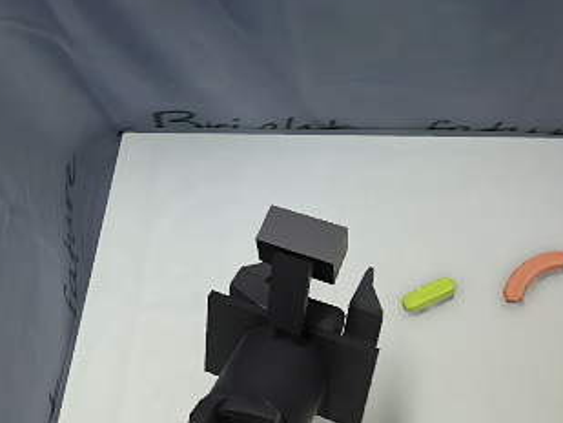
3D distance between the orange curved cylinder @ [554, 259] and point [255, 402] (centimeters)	46.9
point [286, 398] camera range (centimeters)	38.6
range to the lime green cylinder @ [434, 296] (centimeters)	74.1
